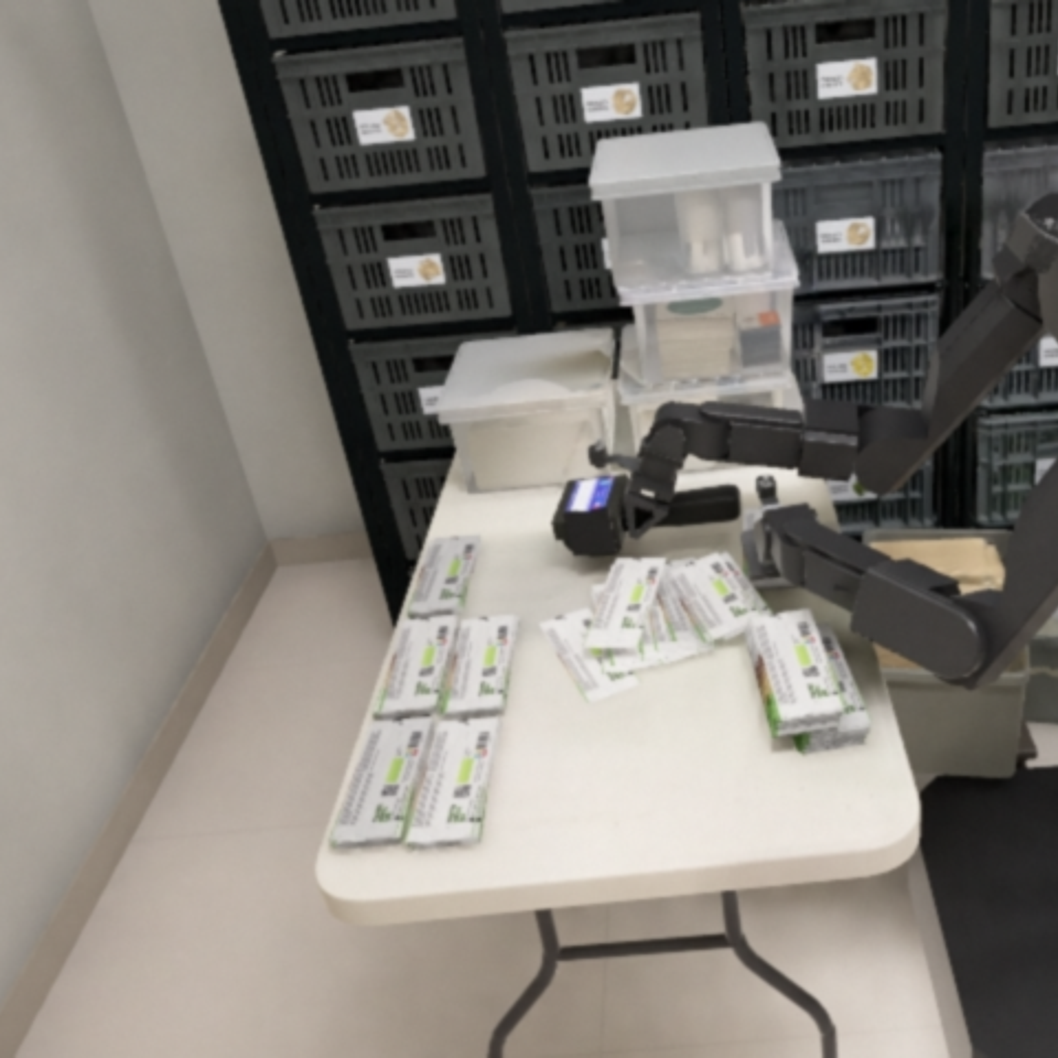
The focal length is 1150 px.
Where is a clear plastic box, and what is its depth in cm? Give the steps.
Pixel: (666, 336)
Edges: (639, 345), (790, 330)
Apparent span = √((790 − 639)² + (345 − 330)²) = 152 px
True span ≈ 25.1 cm
Depth = focal length × true span / apparent span = 1150 × 25.1 / 152 = 189.9 cm
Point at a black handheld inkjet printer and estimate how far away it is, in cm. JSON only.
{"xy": [591, 505], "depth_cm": 174.0}
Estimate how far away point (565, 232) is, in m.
2.325
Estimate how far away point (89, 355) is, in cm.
251.8
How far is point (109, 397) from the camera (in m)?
2.584
